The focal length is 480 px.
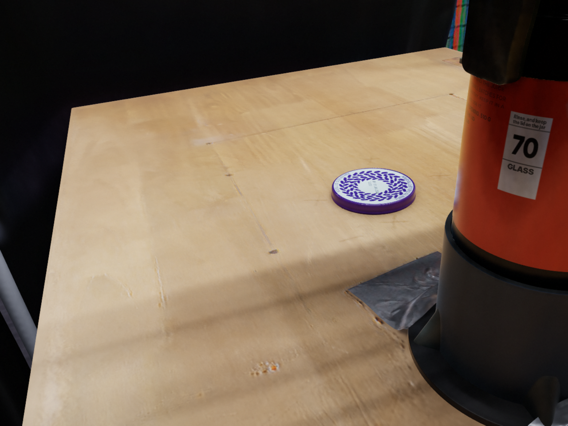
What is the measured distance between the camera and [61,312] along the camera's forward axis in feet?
0.958

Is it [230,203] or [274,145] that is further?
[274,145]

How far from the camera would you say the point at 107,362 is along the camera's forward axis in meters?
0.254

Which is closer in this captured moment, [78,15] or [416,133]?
[416,133]

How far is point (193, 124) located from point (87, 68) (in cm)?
20.6

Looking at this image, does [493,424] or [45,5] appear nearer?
[493,424]

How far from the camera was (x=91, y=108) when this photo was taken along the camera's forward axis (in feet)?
2.163

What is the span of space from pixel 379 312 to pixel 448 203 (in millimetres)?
137

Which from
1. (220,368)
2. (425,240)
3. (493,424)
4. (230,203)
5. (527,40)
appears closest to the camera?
(527,40)

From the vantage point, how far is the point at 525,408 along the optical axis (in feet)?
0.677

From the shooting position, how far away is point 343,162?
1.465 ft

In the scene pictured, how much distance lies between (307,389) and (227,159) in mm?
287

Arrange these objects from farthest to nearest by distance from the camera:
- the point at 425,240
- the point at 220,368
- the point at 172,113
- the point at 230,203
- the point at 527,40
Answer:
the point at 172,113 → the point at 230,203 → the point at 425,240 → the point at 220,368 → the point at 527,40

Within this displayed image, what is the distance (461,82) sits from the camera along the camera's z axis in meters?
0.634

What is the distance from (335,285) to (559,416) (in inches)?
5.18

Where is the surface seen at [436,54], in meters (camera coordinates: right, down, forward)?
(0.243, -0.253, 0.773)

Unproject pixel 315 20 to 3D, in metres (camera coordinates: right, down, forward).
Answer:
(0.048, -0.294, 0.740)

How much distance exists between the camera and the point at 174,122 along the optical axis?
1.915 ft

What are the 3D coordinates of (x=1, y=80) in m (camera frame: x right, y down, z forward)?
(-0.378, -0.178, 0.647)

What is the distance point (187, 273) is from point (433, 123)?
327 mm

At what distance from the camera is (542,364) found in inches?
7.64

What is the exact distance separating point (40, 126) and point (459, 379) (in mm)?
659

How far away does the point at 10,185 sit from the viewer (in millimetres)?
729
